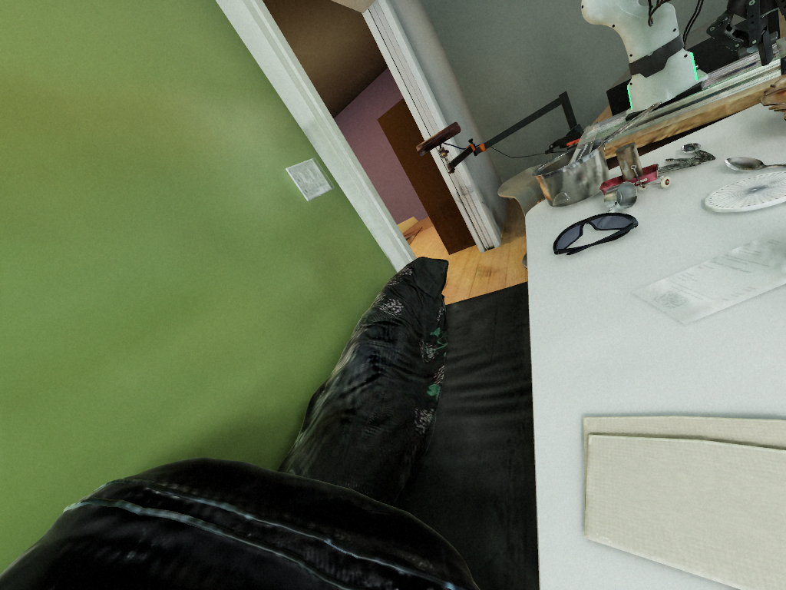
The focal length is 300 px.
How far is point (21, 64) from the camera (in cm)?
54.1
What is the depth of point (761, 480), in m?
0.199
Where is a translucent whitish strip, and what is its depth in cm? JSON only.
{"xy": [741, 267], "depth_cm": 35.1}
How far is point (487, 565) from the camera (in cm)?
42.3
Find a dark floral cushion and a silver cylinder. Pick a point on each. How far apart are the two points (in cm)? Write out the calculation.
Dark floral cushion: at (397, 404), depth ≈ 67.0 cm
Silver cylinder: at (627, 157), depth ≈ 59.5 cm
Offset across the image ≈ 69.8 cm
Depth offset = 67.0 − 59.5 = 7.5 cm
Total distance = √(offset across the image² + depth offset²) = √(69.8² + 7.5²) = 70.2 cm
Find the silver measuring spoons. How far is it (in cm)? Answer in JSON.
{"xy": [706, 157], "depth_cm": 59.2}
